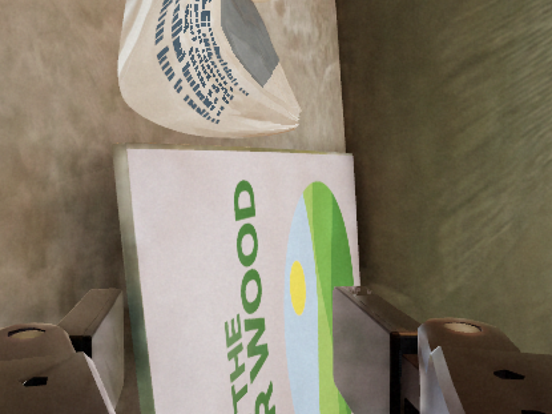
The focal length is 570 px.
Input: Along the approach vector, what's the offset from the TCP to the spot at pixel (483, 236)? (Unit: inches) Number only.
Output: 7.0
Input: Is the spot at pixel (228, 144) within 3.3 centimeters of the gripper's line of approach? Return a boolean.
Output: false
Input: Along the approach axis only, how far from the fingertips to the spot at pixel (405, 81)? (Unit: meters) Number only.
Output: 0.174
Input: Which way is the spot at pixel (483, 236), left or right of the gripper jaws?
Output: right
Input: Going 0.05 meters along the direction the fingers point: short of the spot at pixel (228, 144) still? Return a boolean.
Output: true
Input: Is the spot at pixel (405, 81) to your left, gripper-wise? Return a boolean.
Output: false
